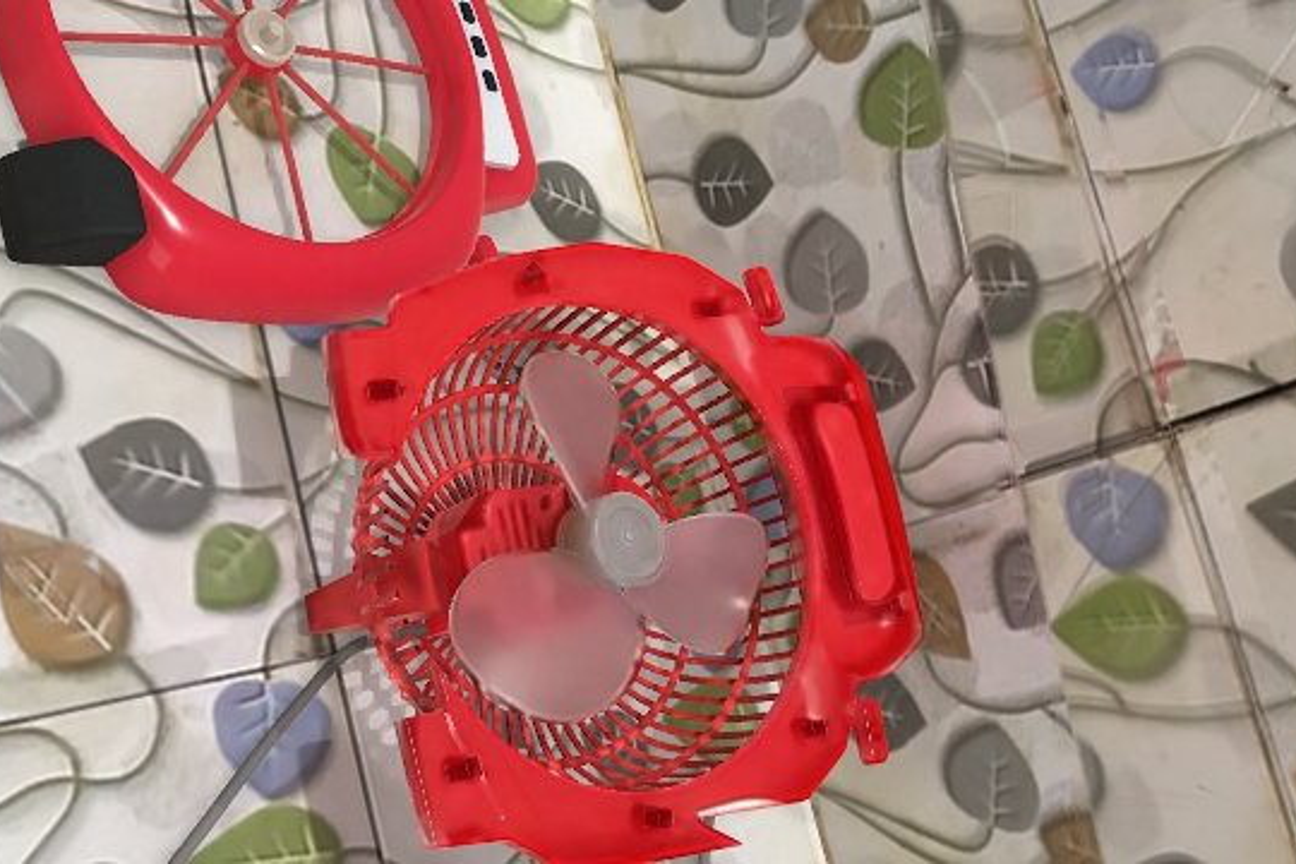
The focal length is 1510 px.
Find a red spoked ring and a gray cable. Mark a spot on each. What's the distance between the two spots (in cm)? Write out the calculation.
Red spoked ring: pixel (188, 253), depth ≈ 58.6 cm
Gray cable: pixel (183, 858), depth ≈ 54.1 cm
Difference in the image plane ≈ 22.2 cm
Depth difference = 58.6 − 54.1 = 4.5 cm
Total distance = √(difference in the image plane² + depth difference²) = √(22.2² + 4.5²) = 22.7 cm
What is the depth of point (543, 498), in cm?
64.8
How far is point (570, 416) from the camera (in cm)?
63.4
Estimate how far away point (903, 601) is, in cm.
70.6
